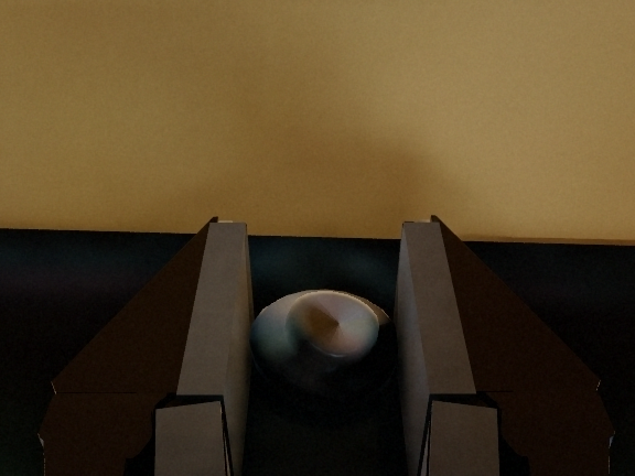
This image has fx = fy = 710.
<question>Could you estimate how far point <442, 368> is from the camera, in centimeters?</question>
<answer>about 9.3 cm</answer>
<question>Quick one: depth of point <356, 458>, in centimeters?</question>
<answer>about 11.6 cm</answer>
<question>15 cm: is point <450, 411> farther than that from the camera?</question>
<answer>no</answer>
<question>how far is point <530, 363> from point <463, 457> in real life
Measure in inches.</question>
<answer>about 0.7 in</answer>
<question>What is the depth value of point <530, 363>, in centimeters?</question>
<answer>about 9.5 cm</answer>
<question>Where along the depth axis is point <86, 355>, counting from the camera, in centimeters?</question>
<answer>about 9.6 cm</answer>
